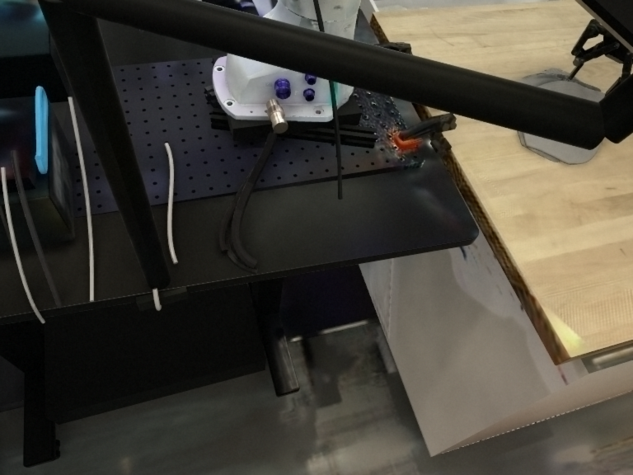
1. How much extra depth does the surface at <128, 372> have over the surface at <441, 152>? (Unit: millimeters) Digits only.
377
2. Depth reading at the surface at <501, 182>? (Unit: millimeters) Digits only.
811
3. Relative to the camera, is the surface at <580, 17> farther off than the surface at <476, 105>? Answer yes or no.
Yes
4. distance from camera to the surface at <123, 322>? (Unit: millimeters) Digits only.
1284
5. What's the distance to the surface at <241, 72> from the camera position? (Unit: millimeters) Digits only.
667
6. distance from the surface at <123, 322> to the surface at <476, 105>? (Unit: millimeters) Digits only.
1250
